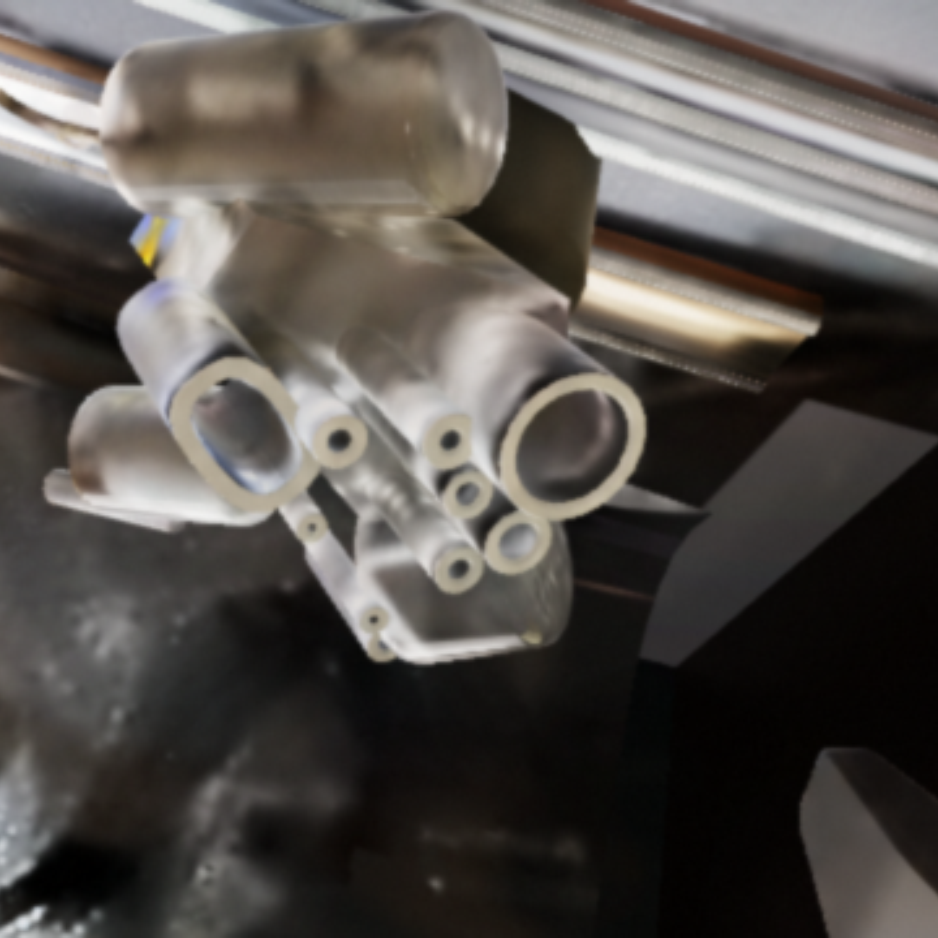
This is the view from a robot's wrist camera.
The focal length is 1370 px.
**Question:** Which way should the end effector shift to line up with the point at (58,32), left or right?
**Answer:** left

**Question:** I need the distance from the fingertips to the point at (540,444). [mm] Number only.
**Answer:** 42

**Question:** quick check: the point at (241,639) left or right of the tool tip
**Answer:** left

